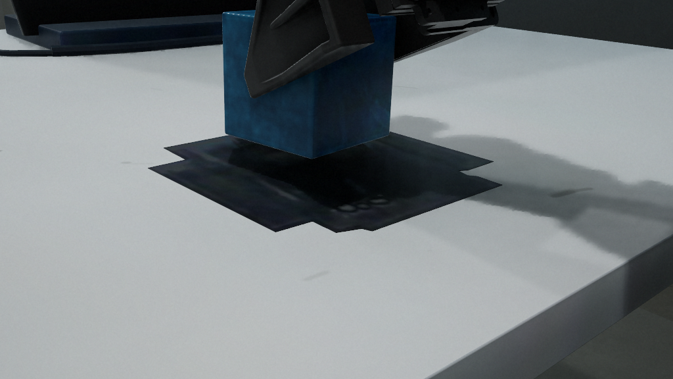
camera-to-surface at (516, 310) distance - 21 centimetres
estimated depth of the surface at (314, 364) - 18 centimetres
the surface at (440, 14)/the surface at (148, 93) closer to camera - the surface at (440, 14)
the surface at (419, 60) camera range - 64 centimetres
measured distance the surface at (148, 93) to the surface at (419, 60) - 28 centimetres
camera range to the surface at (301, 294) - 21 centimetres
